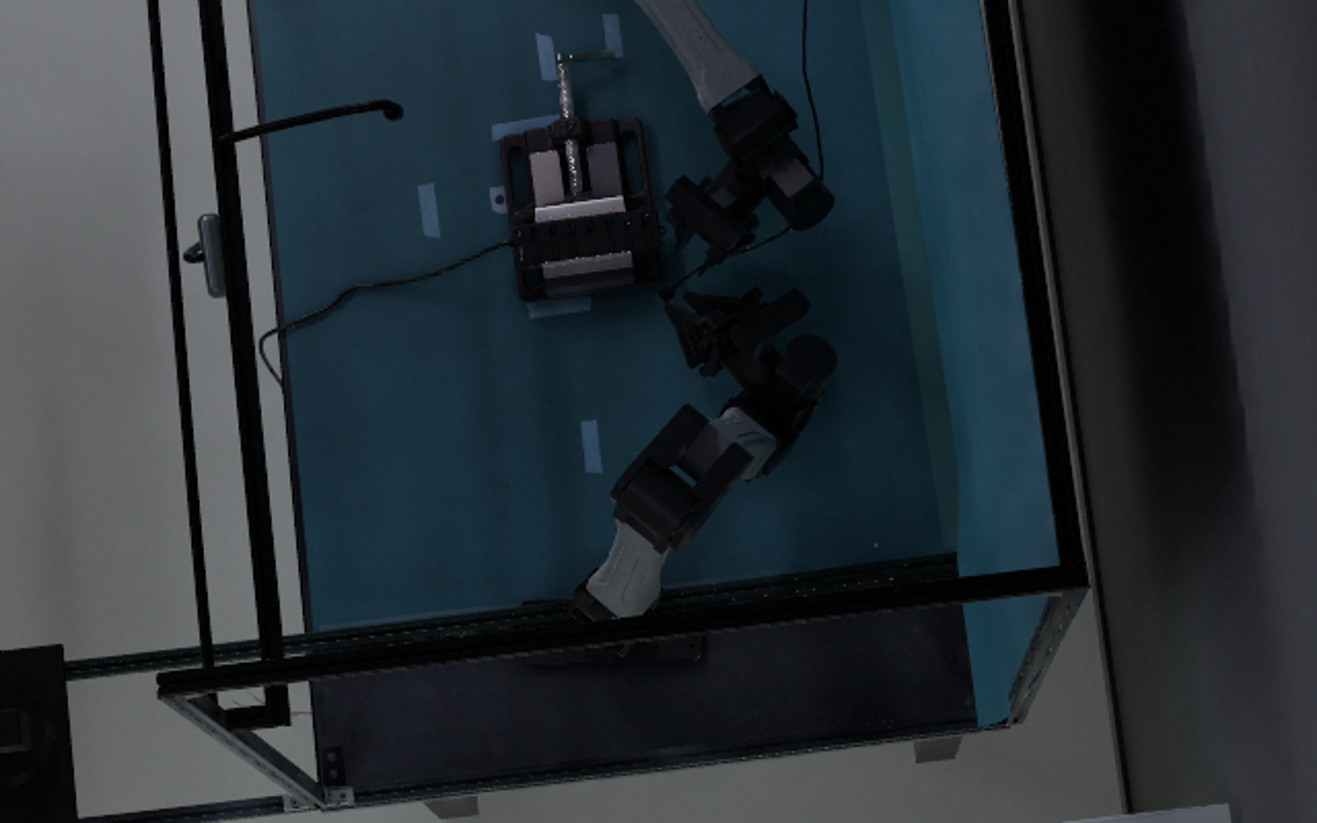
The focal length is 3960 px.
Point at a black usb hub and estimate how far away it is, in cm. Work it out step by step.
Location: (583, 243)
Edge pixels: (514, 248), (664, 229)
Span in the image = √((664 − 514)² + (248 − 229)²) = 151 px
True span ≈ 16.9 cm
Depth = focal length × true span ÷ span in the image = 3960 × 16.9 ÷ 151 = 443.2 cm
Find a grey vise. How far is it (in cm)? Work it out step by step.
Location: (603, 194)
Edge pixels: (559, 55), (582, 217)
Span in the image = √((582 − 559)² + (217 − 55)²) = 164 px
True span ≈ 19.2 cm
Depth = focal length × true span ÷ span in the image = 3960 × 19.2 ÷ 164 = 463.6 cm
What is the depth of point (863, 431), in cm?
441.5
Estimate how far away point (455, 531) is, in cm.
441.1
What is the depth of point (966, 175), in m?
3.87
